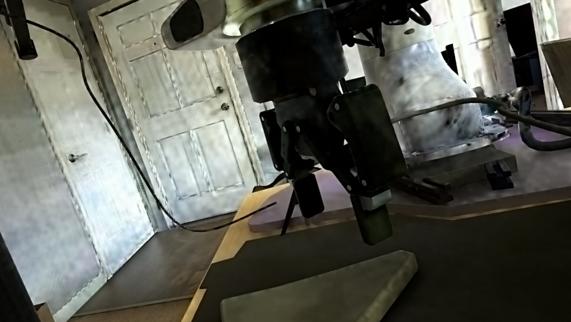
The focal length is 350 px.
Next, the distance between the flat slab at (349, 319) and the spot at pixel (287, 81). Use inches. 6.8 in
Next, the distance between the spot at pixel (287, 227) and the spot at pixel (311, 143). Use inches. 10.3 in
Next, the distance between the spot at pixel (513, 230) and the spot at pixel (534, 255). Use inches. 1.8 in
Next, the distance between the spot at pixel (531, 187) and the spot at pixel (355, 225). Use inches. 7.4 in
